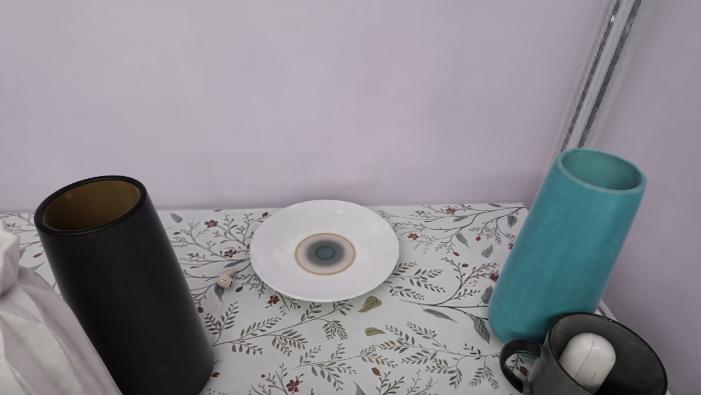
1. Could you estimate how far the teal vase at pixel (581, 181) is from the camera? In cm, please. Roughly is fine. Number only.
33
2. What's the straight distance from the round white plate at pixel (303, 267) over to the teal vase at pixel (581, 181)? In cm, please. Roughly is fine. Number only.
33
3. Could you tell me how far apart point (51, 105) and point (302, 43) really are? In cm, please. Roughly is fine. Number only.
34
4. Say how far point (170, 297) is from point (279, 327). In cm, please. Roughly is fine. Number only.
16
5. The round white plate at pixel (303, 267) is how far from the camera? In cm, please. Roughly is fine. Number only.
53
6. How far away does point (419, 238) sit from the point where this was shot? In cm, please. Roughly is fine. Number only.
60
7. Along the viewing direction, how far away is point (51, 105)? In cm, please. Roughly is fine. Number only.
54
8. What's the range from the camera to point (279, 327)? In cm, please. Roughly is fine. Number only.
46
